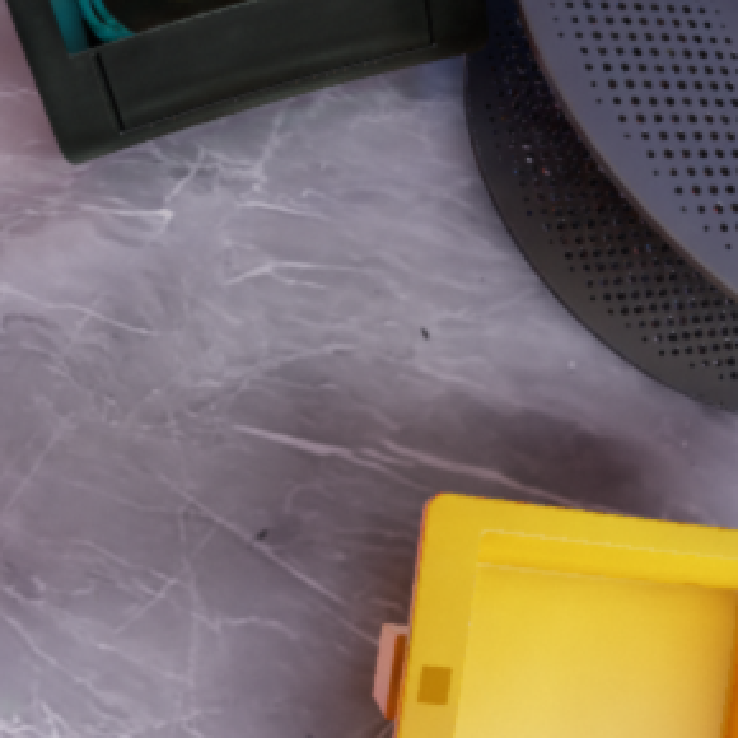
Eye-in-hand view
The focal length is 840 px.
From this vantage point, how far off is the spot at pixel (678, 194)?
17.5 centimetres
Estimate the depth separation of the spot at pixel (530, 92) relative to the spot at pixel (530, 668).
4.0 centimetres
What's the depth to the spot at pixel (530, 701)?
21.0 centimetres
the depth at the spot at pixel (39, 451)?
21.8 centimetres
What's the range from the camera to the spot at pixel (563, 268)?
23.8 centimetres
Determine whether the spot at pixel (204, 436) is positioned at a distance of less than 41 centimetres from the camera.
yes
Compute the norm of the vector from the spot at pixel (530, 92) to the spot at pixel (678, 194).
9.2 centimetres
